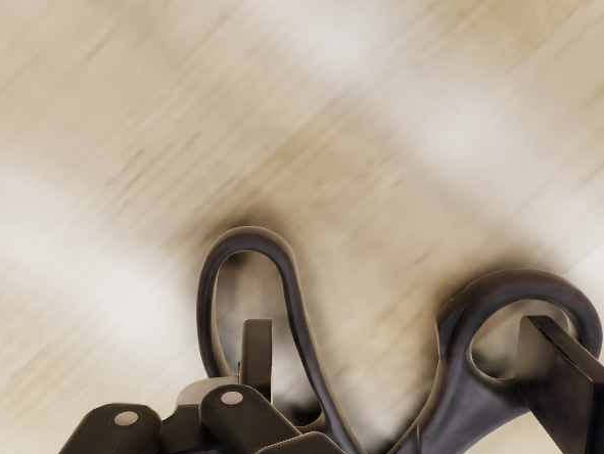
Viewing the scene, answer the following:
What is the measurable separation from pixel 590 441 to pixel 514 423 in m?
0.054

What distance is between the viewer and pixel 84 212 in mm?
158

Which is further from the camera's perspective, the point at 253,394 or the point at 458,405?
the point at 458,405

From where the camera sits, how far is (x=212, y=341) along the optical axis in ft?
0.511

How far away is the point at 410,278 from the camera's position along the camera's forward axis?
0.549 feet

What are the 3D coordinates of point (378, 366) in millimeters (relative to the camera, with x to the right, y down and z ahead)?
(21, 39, 174)

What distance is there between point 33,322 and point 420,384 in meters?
0.107

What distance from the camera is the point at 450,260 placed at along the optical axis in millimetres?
167

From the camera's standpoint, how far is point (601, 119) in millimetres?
159

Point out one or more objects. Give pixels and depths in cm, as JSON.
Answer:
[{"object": "scissors", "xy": [452, 427], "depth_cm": 16.7}]

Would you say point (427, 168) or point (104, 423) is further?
point (427, 168)

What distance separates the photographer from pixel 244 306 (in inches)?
6.57

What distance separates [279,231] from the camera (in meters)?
0.162

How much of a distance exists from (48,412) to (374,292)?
96mm

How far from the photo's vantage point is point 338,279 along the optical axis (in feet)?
0.545

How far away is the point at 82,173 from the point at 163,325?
4.5 centimetres

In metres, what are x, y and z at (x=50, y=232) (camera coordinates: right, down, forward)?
(-0.064, 0.001, 0.159)

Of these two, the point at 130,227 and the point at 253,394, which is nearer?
the point at 253,394
